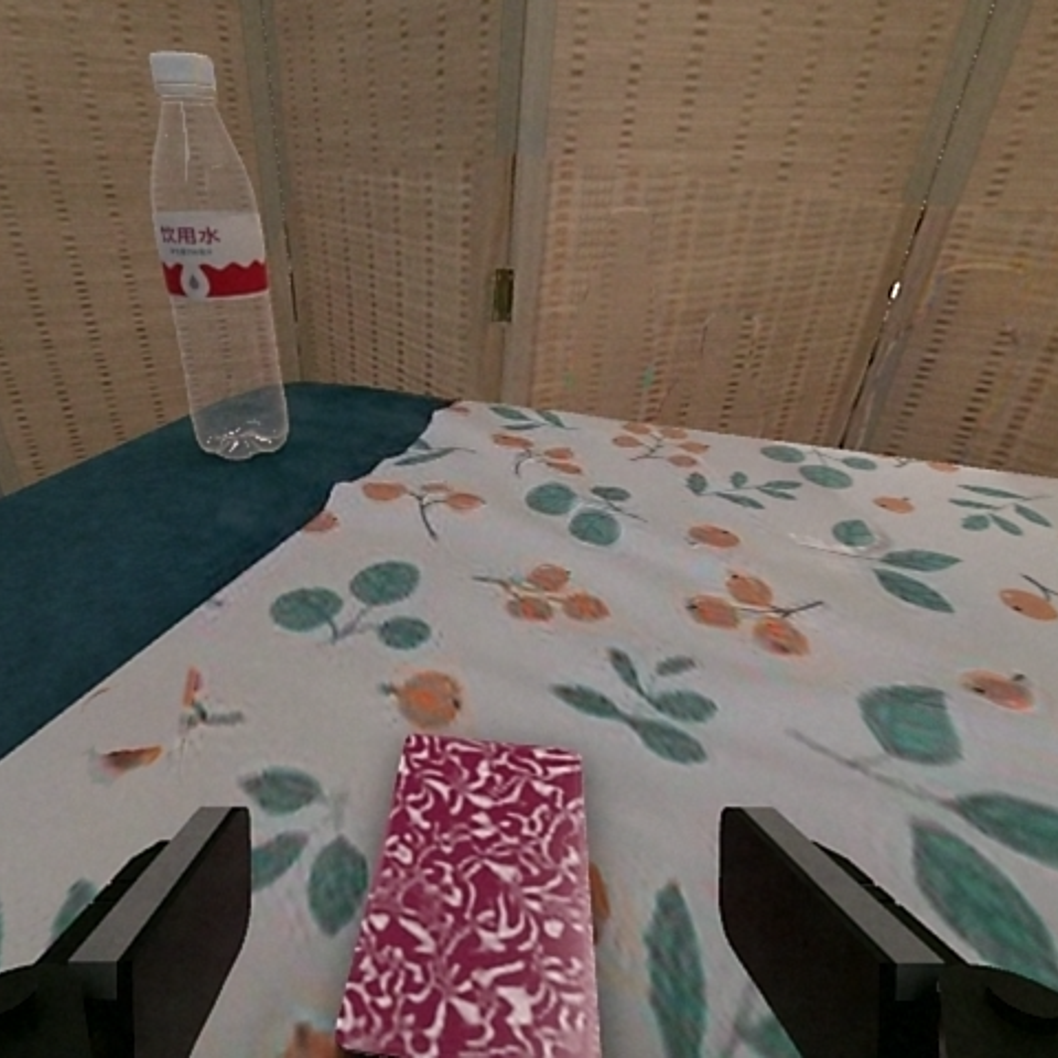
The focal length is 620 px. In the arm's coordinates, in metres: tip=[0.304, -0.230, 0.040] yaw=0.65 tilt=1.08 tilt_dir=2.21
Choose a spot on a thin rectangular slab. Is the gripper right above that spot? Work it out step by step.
Thin rectangular slab: pixel (474, 882)
Going straight down, the gripper lands at: (473, 1032)
Error right in the picture ≈ 0.001 m
Error up in the picture ≈ 0.033 m
Picture right, in the arm's axes = (cos(yaw), sin(yaw)) = (cos(0.65), sin(0.65)) = (0.796, 0.605)
Picture up, in the arm's axes = (-sin(yaw), cos(yaw)) = (-0.605, 0.796)
Move = error right · picture right + error up · picture up = 0.001 · (0.796, 0.605) + 0.033 · (-0.605, 0.796) = (-0.019, 0.027) m
Target = tip + move = (0.304, -0.230) + (-0.019, 0.027) = (0.285, -0.203) m
Distance to move = √((-0.019)² + 0.027²) = 0.033 m
Lined up (within 0.02 m)? 0.033 ≥ 0.02, so no
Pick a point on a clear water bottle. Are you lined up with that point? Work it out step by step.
Clear water bottle: pixel (217, 252)
Going straight down, the gripper lands at: (473, 1032)
Error right in the picture ≈ -0.136 m
Error up in the picture ≈ 0.320 m
Picture right, in the arm's axes = (cos(yaw), sin(yaw)) = (cos(0.65), sin(0.65)) = (0.796, 0.605)
Picture up, in the arm's axes = (-sin(yaw), cos(yaw)) = (-0.605, 0.796)
Move = error right · picture right + error up · picture up = -0.136 · (0.796, 0.605) + 0.320 · (-0.605, 0.796) = (-0.302, 0.172) m
Target = tip + move = (0.304, -0.230) + (-0.302, 0.172) = (0.002, -0.058) m
Distance to move = √((-0.302)² + 0.172²) = 0.348 m
Lined up (within 0.02 m)? 0.348 ≥ 0.02, so no
